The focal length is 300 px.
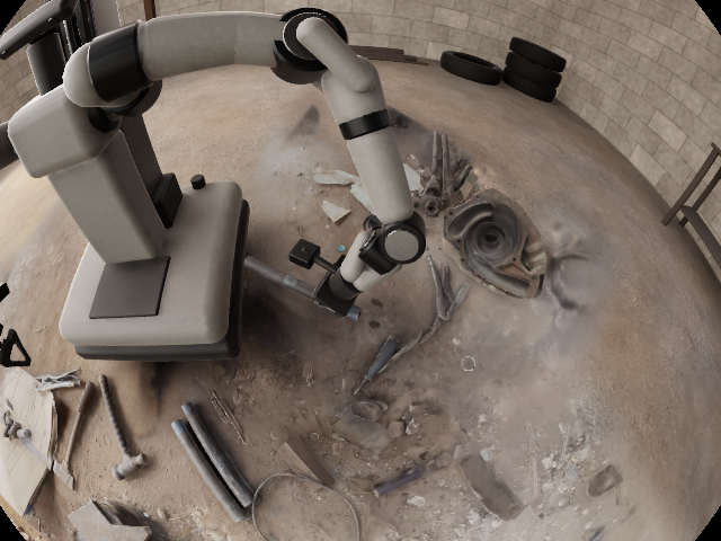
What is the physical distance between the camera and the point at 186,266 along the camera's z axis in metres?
0.560

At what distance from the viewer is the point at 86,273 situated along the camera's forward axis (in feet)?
1.683

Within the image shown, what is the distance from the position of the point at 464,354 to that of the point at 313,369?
386mm

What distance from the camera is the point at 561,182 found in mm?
1375

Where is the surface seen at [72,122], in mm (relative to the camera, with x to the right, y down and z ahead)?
(-403, -207, 235)

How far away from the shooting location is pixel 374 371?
66.0 cm

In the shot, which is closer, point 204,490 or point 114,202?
point 114,202

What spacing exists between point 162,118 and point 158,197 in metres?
1.443

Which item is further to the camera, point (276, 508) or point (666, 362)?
point (666, 362)

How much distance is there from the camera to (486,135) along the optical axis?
5.103 feet

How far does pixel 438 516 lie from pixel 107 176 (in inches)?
36.92

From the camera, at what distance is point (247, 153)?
118.7 cm

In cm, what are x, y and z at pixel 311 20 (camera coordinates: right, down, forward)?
(-5.0, -25.4, 22.4)

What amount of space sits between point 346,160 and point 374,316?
729 mm

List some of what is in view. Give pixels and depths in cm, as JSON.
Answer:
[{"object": "grey pipe", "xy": [187, 409], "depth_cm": 54.5}, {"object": "cardboard sheet", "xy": [52, 404], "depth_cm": 43.9}, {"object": "metal casting", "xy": [488, 253], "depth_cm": 77.2}]

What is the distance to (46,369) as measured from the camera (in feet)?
1.704

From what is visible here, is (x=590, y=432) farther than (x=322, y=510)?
Yes

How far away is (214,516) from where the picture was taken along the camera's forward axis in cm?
42.8
